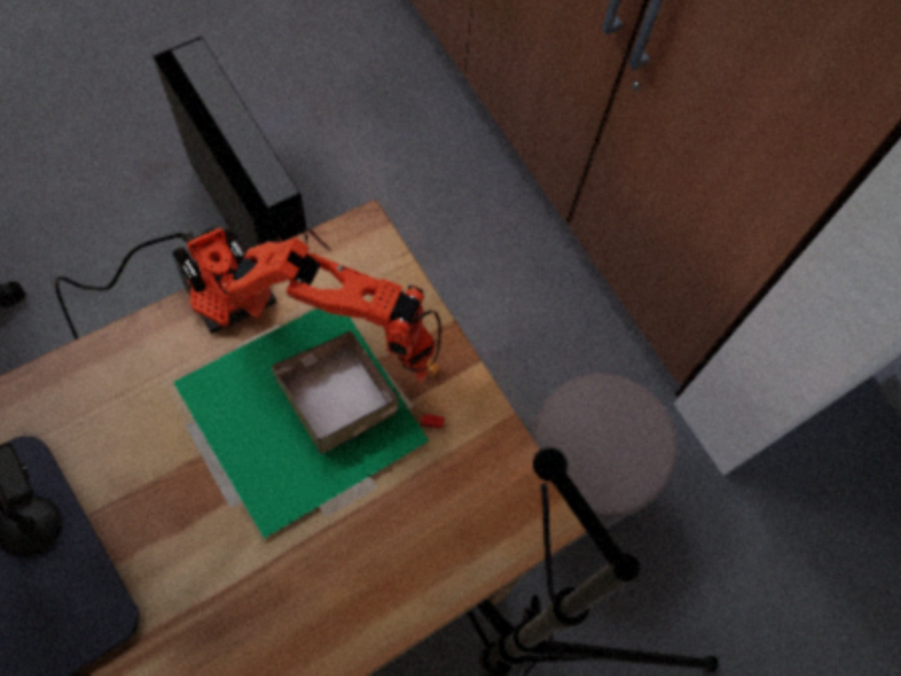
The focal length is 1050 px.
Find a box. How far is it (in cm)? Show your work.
Pixel: (336, 407)
Edges: (313, 348), (361, 432)
Size in pixels = sqrt((361 - 313)^2 + (432 - 348)^2) = 97 px
Actual size ≈ 13.2 cm
Distance from the camera = focal length * actual size / size in pixels = 1050 * 13.2 / 97 = 142.9 cm
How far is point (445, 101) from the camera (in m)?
2.520
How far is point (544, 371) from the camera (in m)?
2.310
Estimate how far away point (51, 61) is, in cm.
238.7
